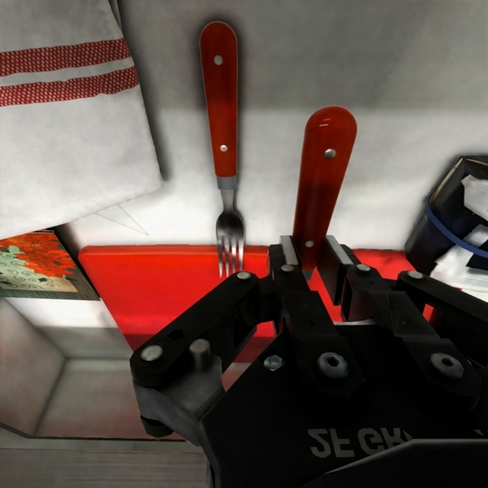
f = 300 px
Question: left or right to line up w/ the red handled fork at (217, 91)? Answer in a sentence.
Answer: Relative to the end effector, the red handled fork at (217, 91) falls on the left.

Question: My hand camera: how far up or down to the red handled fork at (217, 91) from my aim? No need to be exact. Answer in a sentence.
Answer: In the tool frame, the up-or-down offset from the tool line to the red handled fork at (217, 91) is 8 cm up.

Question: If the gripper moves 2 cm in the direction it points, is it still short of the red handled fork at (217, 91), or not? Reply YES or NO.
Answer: YES

